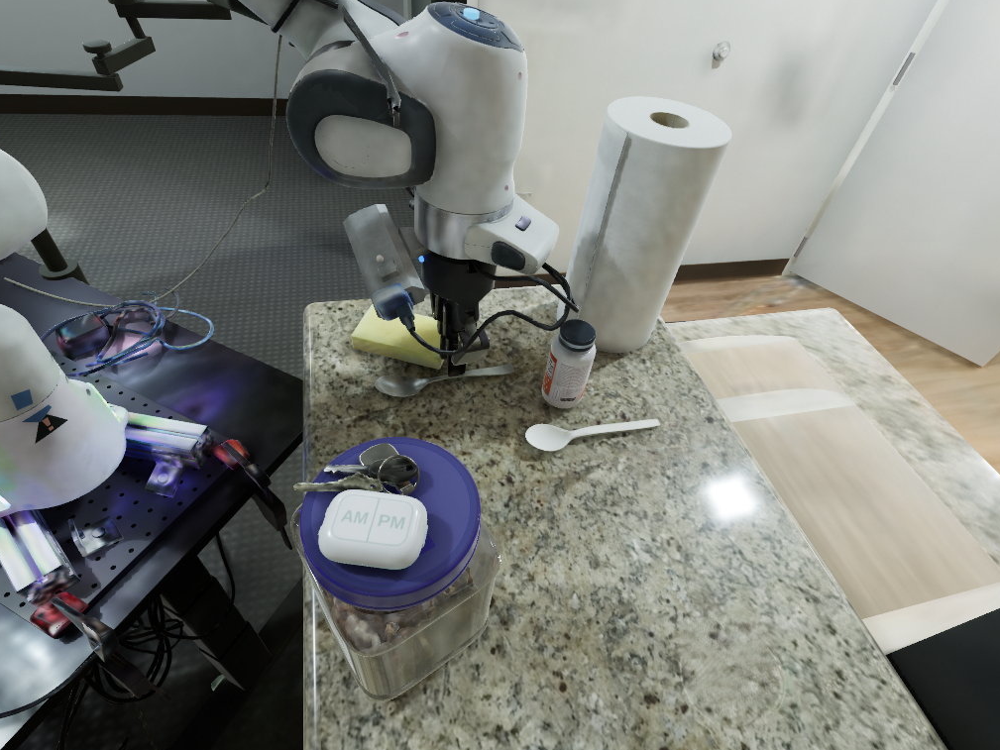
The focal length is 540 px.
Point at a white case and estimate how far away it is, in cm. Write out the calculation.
Location: (369, 513)
Edges: (323, 522), (425, 536)
Apparent size = sqrt((425 - 323)^2 + (536 - 522)^2) = 103 px
Physical size ≈ 6.0 cm
Distance = focal length * physical size / apparent size = 540 * 6.0 / 103 = 31.5 cm
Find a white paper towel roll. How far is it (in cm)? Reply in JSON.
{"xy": [636, 160], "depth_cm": 54.7}
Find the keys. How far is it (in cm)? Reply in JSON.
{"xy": [387, 471], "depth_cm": 35.2}
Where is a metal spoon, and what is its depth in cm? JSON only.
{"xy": [412, 385], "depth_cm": 64.5}
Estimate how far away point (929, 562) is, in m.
0.659
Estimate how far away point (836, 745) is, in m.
0.436
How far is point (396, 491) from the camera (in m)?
0.355
